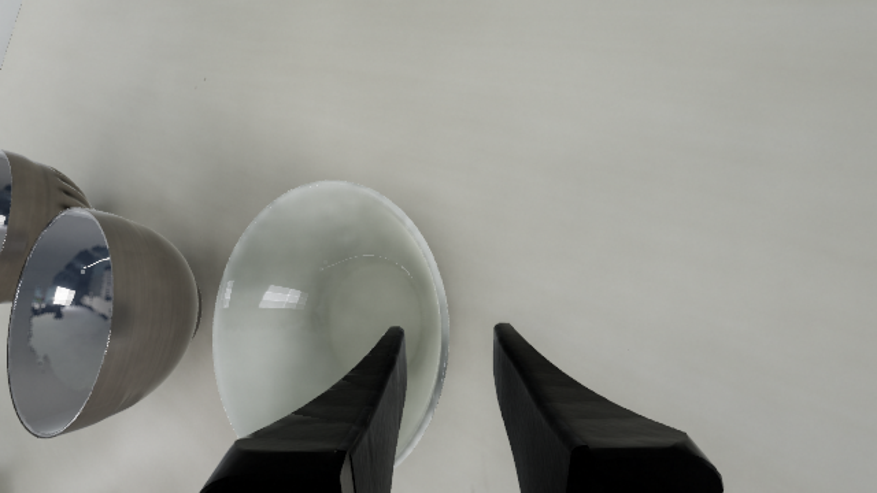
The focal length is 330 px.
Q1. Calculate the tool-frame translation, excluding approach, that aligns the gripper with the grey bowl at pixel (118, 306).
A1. 18.2 centimeters to the left; 1.4 centimeters down

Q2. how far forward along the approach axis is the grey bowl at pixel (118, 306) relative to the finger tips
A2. 6.0 centimeters

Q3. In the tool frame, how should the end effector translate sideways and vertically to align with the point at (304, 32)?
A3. 10.5 centimeters to the left; 15.1 centimeters up

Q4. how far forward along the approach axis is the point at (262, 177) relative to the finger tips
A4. 14.9 centimeters

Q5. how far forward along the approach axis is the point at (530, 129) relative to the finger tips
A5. 7.4 centimeters

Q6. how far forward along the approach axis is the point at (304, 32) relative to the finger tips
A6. 18.2 centimeters

